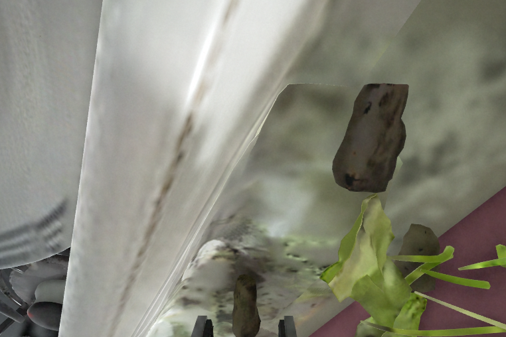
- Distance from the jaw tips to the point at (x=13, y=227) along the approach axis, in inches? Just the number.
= 0.8
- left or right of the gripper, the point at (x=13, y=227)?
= left
